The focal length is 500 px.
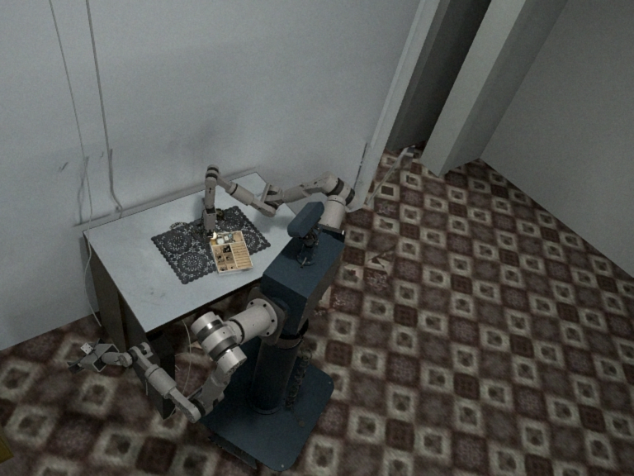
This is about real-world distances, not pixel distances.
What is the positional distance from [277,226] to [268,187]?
0.348m

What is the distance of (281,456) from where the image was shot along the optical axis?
2158 millimetres

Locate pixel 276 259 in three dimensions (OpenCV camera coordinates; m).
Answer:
(-0.126, 0.066, 1.567)

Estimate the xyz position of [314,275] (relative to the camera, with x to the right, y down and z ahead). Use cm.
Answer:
(-0.9, 11.7, 155.2)

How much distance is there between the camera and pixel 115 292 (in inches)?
82.20

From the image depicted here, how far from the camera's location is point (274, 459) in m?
2.145

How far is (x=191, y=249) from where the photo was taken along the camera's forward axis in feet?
7.259

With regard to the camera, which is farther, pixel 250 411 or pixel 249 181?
pixel 249 181

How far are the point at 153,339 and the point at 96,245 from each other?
47.9 cm

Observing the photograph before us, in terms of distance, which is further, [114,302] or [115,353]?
[114,302]

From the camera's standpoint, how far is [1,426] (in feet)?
7.241

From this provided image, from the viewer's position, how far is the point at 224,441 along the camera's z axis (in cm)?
226.7

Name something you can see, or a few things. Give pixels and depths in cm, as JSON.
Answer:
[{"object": "dark grey lace mat", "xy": [165, 245], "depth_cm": 219.9}, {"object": "jewelry organizer tray", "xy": [245, 260], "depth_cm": 221.1}]

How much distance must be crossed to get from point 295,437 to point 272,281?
1.038m

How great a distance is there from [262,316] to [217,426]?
38.59 inches

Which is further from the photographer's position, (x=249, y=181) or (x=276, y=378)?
(x=249, y=181)

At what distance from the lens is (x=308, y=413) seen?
7.583ft

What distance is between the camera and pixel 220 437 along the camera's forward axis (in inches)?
89.57
